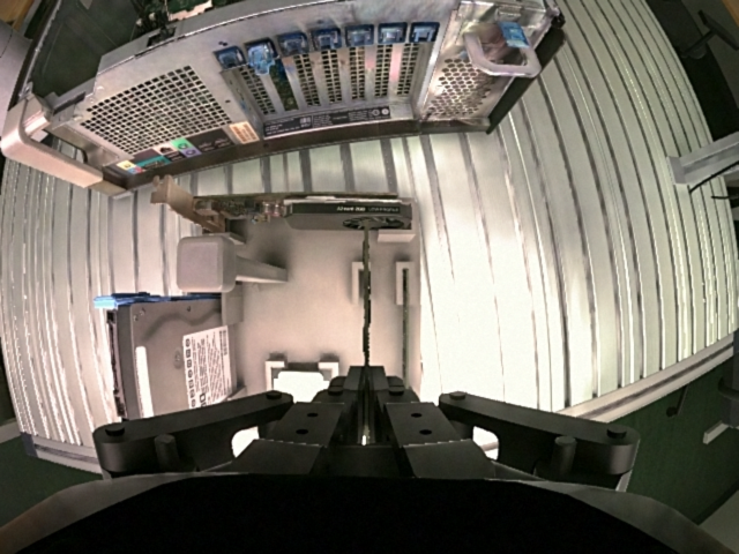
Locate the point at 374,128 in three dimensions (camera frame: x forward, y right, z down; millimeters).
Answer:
(290, 5, -137)

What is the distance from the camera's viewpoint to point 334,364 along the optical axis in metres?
0.280

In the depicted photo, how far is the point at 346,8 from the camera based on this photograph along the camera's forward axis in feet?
0.473

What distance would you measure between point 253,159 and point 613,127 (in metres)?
0.430

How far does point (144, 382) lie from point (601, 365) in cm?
41.2

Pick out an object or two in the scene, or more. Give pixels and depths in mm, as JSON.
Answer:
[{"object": "gpu", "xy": [261, 209], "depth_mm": 242}]

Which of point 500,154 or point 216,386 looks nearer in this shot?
point 216,386

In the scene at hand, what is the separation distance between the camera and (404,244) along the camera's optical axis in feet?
0.981

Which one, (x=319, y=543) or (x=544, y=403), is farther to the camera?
(x=544, y=403)

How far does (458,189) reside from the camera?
0.309 meters

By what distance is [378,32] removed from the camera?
16.8cm

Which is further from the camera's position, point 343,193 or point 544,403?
point 544,403

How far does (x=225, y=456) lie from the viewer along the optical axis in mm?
72

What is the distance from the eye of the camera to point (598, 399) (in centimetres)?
30.2

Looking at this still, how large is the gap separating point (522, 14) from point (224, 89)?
20.5cm

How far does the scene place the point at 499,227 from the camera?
308 millimetres

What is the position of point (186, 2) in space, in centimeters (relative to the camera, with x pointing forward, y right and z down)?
(29.1, -24.0, -36.0)

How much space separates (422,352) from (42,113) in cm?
37.5
